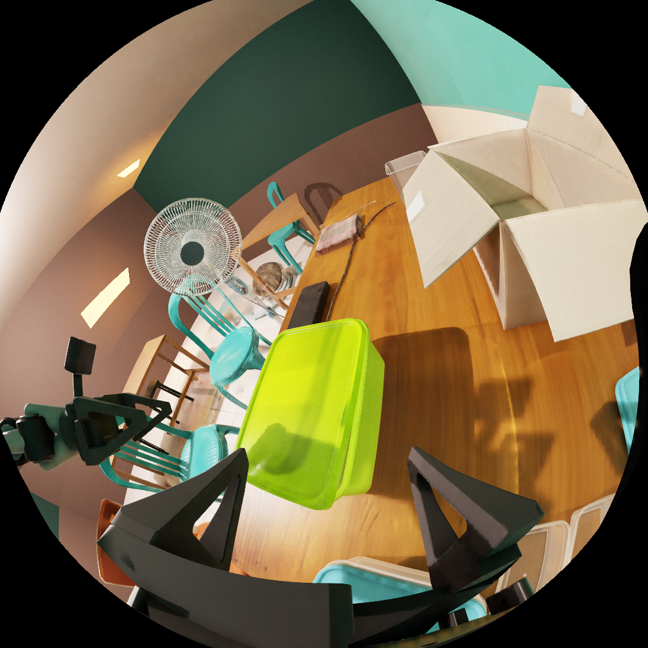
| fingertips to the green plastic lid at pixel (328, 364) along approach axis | 0.174 m |
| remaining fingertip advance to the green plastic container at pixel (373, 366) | 0.197 m |
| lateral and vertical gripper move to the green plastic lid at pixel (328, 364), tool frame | right 0.003 m, then down 0.022 m |
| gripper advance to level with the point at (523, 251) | 0.065 m |
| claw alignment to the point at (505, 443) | right 0.211 m, then down 0.087 m |
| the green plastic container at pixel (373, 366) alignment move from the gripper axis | right 0.064 m, then down 0.037 m |
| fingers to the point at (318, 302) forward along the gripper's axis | 0.431 m |
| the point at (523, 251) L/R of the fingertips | right |
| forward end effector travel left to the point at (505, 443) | 0.063 m |
